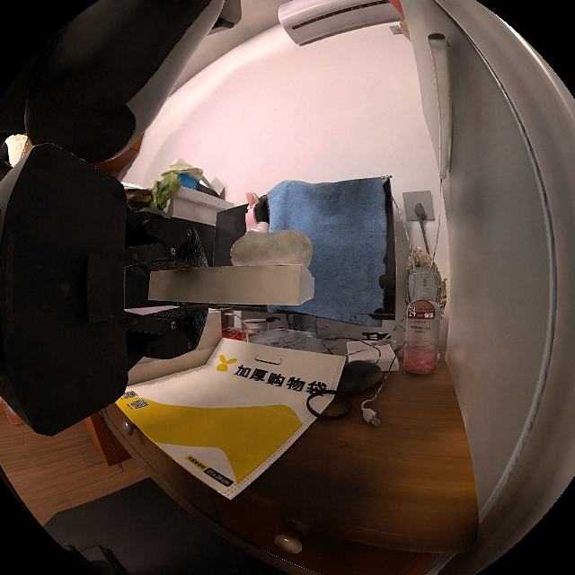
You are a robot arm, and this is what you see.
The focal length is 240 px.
| Euclidean distance the white pink pump bottle near column 421, row 315 to the white yellow shopping bag near column 243, row 391 | 32.3 cm |
| extra depth of the pale green cloth near column 194, row 173 over the black computer monitor near column 392, row 280 | 23.9 cm |
| depth order the white yellow shopping bag near column 243, row 391 vs the thick white book near column 193, row 287 - farther | the white yellow shopping bag |
| camera proximity the point at column 165, row 446 vs the white pink pump bottle near column 421, row 315 | the point at column 165, row 446 |
| how much farther the point at column 199, row 50 is than the point at column 498, row 382 | 84.7 cm |
